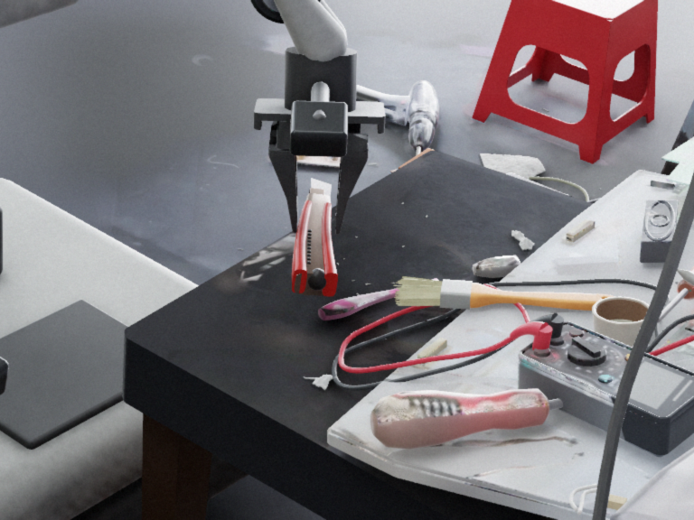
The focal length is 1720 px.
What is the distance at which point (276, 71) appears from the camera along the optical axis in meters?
2.736

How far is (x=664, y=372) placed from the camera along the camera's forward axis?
120.5cm

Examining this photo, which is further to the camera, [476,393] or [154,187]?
[154,187]

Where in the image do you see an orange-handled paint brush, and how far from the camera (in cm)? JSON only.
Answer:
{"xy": [410, 290], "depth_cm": 137.8}

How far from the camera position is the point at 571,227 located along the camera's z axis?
151.5 cm

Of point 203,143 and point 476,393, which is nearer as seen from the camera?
point 476,393

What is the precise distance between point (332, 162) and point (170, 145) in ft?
0.776

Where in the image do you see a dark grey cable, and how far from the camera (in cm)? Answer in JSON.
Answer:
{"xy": [647, 325], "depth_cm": 80.2}

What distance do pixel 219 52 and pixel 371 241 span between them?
132.8cm

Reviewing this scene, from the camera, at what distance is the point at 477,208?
1579 mm

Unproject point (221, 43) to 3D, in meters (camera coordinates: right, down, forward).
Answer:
(-0.205, -0.354, 2.808)

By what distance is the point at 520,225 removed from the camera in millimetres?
1559

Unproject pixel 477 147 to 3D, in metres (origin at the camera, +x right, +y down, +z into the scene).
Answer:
(0.196, -0.169, 2.576)

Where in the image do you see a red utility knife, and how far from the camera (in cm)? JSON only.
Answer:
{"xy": [310, 249], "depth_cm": 135.6}

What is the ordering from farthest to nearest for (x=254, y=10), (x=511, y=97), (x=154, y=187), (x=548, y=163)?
(x=254, y=10)
(x=511, y=97)
(x=548, y=163)
(x=154, y=187)

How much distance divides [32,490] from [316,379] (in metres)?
0.337

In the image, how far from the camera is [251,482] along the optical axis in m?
1.841

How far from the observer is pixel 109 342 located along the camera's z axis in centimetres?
167.5

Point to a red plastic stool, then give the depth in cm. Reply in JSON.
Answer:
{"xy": [629, 22], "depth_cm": 254.1}

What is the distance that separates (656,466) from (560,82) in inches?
67.13

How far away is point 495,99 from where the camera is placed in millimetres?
2626
